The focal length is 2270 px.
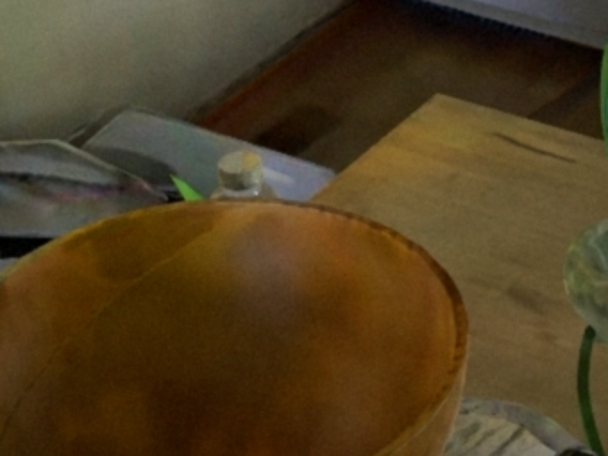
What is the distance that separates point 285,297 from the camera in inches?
50.39

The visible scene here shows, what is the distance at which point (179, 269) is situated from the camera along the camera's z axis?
128.3cm

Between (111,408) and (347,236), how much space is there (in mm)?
165

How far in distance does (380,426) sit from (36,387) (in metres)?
0.19

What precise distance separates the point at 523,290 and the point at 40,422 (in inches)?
20.91

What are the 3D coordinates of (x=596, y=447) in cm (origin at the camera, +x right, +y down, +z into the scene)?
(17.0, 12.8, 131.6)

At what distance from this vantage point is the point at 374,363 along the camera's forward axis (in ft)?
4.10

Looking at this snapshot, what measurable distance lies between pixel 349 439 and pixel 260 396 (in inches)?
2.55

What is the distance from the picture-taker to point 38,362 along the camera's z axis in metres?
1.25

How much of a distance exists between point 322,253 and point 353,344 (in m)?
0.05

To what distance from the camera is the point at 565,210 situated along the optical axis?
1.76m

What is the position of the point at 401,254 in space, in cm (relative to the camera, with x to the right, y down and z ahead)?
(5.3, 1.4, 122.1)

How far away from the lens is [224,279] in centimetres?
128.5

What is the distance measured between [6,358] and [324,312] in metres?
0.18

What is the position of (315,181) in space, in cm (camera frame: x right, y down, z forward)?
(1.6, -6.5, 317.0)

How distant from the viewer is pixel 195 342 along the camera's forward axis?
1.29 meters

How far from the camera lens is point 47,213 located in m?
3.04

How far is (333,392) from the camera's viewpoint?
1.26 meters
